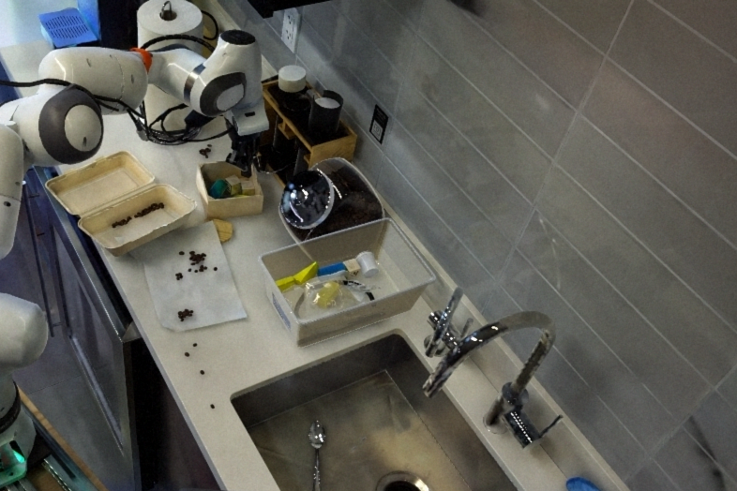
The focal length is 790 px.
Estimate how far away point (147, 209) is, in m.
1.84
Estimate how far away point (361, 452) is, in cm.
167.8
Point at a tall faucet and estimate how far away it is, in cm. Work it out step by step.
Pixel: (502, 409)
Endpoints: (494, 400), (543, 436)
Span in the image = √((543 − 494)² + (436 − 400)²) = 61 px
Actual span ≈ 10.9 cm
Distance = focal length × actual span ÷ span in the image = 790 × 10.9 ÷ 61 = 141.2 cm
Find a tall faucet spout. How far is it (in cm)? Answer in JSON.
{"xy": [495, 328], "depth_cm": 123.8}
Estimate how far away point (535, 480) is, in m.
1.49
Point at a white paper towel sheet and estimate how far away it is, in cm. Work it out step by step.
Pixel: (193, 291)
Endpoints: (151, 294), (228, 267)
Span in the image = √((228 − 151)² + (294 − 267)²) = 82 px
Actual span ≈ 18.2 cm
Distance = focal length × actual span ÷ span in the image = 790 × 18.2 ÷ 82 = 175.3 cm
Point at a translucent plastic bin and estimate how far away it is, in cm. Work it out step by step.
Pixel: (396, 288)
Endpoints: (272, 304), (419, 255)
Span in the image = √((419 − 272)² + (304 − 255)²) = 155 px
Actual span ≈ 33.1 cm
Distance = focal length × actual span ÷ span in the image = 790 × 33.1 ÷ 155 = 168.7 cm
